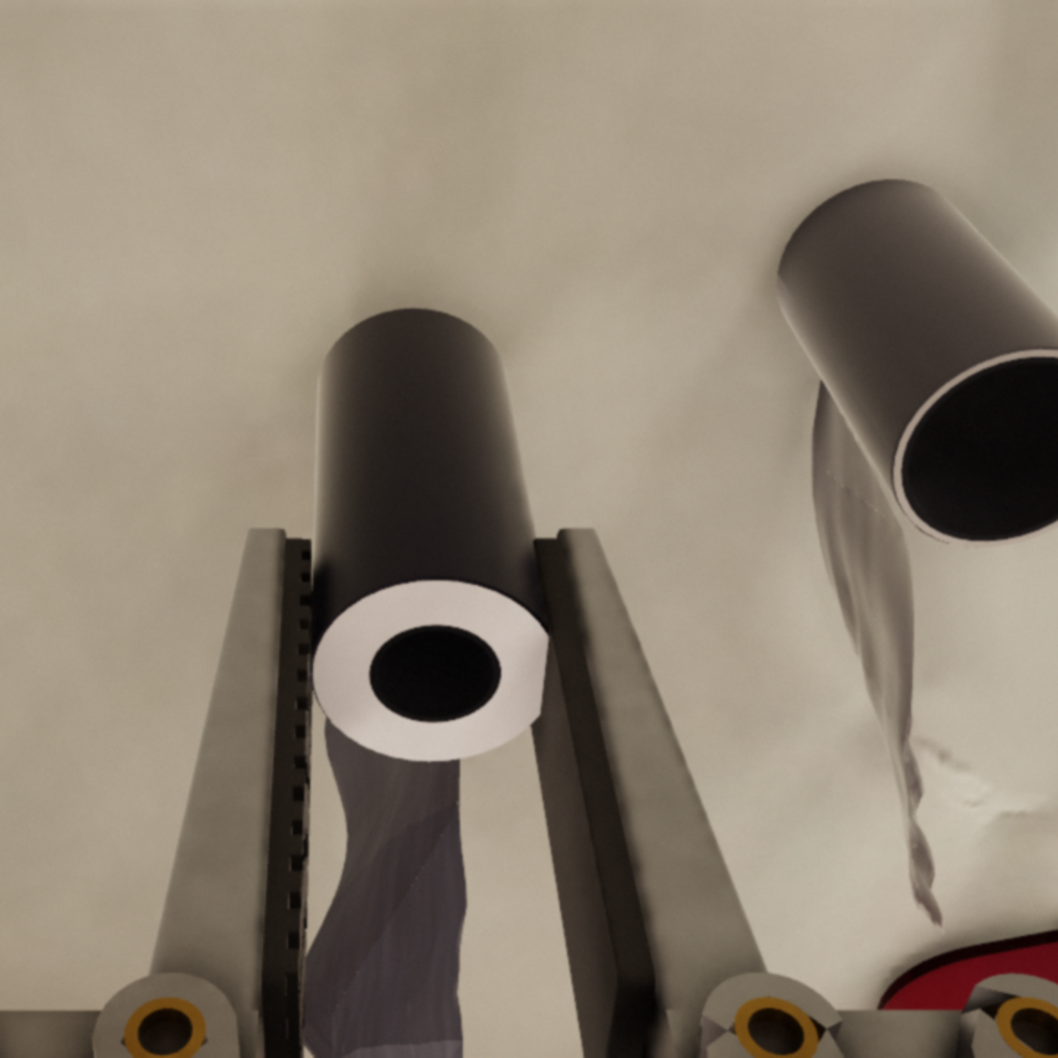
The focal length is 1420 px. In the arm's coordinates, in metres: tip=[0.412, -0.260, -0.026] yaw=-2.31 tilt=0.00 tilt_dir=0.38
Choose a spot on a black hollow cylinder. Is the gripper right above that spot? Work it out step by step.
Black hollow cylinder: pixel (988, 371)
Spot straight below the gripper: (403, 364)
Gap right in the image ≈ 0.064 m
Gap up in the image ≈ 0.027 m
Image right, in the arm's axes = (cos(yaw), sin(yaw)) = (cos(-2.31), sin(-2.31)) = (-0.674, -0.739)
Image up, in the arm's axes = (-sin(yaw), cos(yaw)) = (0.739, -0.674)
Move = gap right * image right + gap up * image up = 0.064 * (-0.674, -0.739) + 0.027 * (0.739, -0.674) = (-0.023, -0.065) m
New position = tip + move = (0.412, -0.260) + (-0.023, -0.065) = (0.389, -0.325) m
Length of the move = sqrt((-0.023)^2 + (-0.065)^2) = 0.069 m
Lined up (within 0.02 m)? 0.069 >= 0.02, so no
